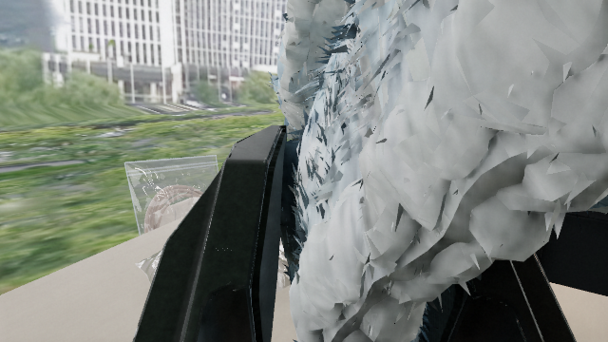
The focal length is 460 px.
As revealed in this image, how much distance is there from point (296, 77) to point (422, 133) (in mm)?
62

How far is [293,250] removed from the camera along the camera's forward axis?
9.0 cm

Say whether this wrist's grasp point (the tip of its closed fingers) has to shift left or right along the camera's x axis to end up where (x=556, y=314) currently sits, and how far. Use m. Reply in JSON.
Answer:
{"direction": "right", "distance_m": 0.026}

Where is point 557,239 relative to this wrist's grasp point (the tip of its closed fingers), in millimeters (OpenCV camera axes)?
(764, 219, 1287)

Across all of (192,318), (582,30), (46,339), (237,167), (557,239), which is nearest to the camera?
(582,30)

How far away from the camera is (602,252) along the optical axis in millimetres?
1337

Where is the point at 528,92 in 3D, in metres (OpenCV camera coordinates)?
(0.011, -0.004, 0.023)

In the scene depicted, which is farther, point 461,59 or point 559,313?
point 559,313

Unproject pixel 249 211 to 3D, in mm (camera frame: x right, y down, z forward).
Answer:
(-8, 6, 67)

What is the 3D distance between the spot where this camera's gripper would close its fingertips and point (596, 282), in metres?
1.563

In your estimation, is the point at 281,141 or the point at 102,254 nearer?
the point at 281,141

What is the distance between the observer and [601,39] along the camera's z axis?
20 mm

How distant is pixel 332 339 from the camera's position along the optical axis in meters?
0.048

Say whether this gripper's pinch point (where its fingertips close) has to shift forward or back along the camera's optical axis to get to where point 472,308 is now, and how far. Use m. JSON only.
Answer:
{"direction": "back", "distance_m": 0.048}

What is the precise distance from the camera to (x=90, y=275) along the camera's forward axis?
536mm

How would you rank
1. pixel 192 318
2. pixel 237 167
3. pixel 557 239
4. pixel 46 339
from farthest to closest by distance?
pixel 557 239
pixel 46 339
pixel 237 167
pixel 192 318

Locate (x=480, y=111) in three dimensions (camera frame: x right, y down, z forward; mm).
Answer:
(9, -3, 24)

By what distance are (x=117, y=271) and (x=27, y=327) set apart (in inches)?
4.75

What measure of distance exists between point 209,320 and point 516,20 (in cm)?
4.9

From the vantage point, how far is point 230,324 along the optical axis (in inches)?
2.45

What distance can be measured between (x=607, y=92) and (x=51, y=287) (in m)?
0.584

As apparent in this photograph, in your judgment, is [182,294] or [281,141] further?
[281,141]

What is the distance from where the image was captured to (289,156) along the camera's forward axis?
9.8 centimetres

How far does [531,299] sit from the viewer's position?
0.064 m

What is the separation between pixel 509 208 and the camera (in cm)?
2.7

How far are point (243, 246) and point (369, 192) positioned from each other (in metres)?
0.031

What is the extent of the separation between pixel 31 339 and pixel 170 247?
443 mm
